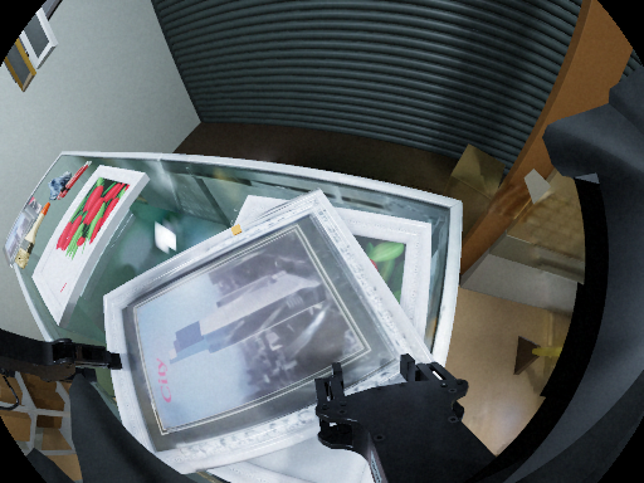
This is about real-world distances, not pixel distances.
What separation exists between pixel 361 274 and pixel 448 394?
16.1 cm

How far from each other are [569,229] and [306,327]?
112.7cm

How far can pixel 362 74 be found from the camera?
150.7cm

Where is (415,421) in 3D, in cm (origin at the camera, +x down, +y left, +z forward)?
(8.4, -4.4, 9.1)

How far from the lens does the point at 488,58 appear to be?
1.042 m

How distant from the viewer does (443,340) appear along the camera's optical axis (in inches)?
9.66

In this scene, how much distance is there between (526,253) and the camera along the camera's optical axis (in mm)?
912

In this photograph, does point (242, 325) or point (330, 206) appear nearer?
point (242, 325)

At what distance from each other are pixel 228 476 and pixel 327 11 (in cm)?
198.4

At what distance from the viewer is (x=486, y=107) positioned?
1.331 m

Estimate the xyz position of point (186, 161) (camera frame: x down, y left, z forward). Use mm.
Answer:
(-160, 272, 440)

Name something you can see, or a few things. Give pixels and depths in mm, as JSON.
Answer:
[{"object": "blue denim rag", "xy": [57, 183], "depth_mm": 466}]

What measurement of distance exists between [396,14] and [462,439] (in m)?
1.803

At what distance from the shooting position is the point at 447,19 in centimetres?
94.2

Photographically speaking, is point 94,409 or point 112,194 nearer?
point 94,409

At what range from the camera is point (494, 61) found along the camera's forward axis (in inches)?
40.60

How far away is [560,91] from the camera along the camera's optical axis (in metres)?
0.373
